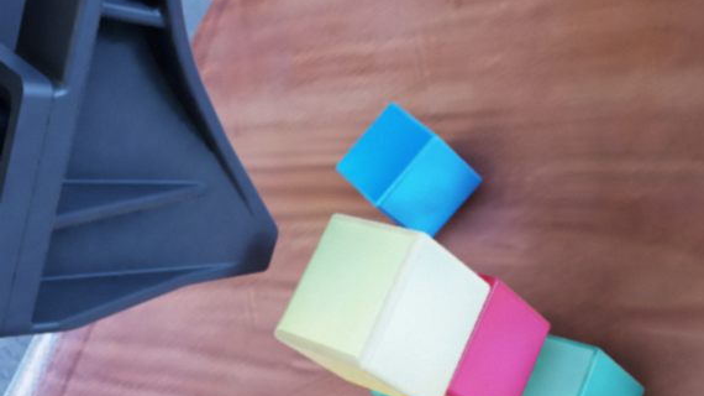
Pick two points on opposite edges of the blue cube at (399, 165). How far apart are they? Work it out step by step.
True span: about 4.0 cm
Edges: (363, 133), (454, 213)
Apparent span = sqrt((454 - 363)^2 + (213 - 133)^2) = 121 px
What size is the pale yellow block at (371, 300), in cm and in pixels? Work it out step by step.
True span: about 3.9 cm
Edges: (304, 271), (466, 341)
Apparent span = sqrt((466 - 304)^2 + (341 - 271)^2) = 176 px
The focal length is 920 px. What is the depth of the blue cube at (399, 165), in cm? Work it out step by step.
Depth = focal length * true span / apparent span = 920 * 4.0 / 121 = 30.4 cm
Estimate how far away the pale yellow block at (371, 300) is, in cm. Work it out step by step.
Depth = focal length * true span / apparent span = 920 * 3.9 / 176 = 20.4 cm
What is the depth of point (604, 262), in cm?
26.6
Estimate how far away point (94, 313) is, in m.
0.183
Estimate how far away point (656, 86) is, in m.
0.285
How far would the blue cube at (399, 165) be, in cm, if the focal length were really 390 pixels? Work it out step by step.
Depth = focal length * true span / apparent span = 390 * 4.0 / 121 = 12.9 cm
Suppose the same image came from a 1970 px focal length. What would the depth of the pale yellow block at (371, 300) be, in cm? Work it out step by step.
Depth = focal length * true span / apparent span = 1970 * 3.9 / 176 = 43.7 cm
